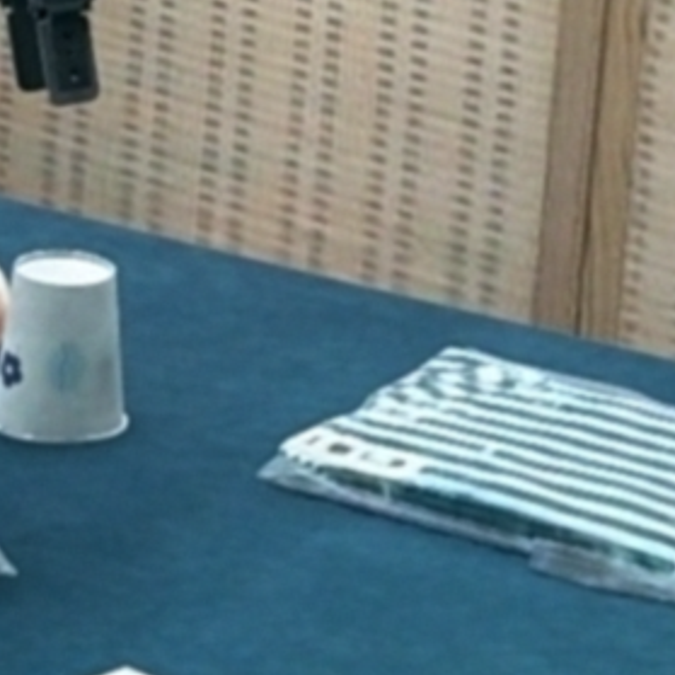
1. For this image, is the camera closer to pixel [332, 66] or not, when compared with the white paper cup near [71, 315]? Reply YES or NO.
NO
2. How far away from the viewer does pixel [427, 393] sit?
2.27 meters
3. Who's closer to the camera, pixel [223, 436] or pixel [468, 204]?
pixel [223, 436]
4. I'm wondering how far pixel [673, 39] is from pixel [547, 39].
0.08 meters
5. Is the gap between the camera and pixel [673, 39] smaller than 1.6 meters? Reply YES or NO.
NO
6. depth from camera for pixel [547, 39]
2.67 meters
